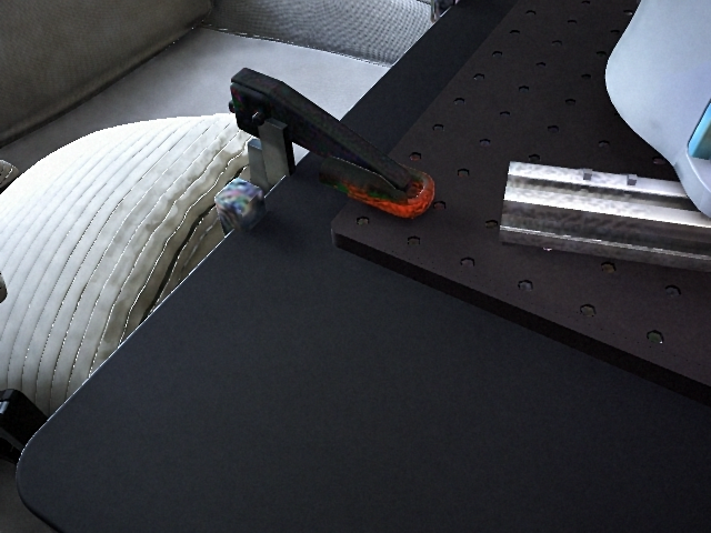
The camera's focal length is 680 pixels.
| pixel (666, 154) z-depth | 0.278 m. |
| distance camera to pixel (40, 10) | 0.945 m. |
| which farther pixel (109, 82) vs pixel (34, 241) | Pixel (109, 82). |
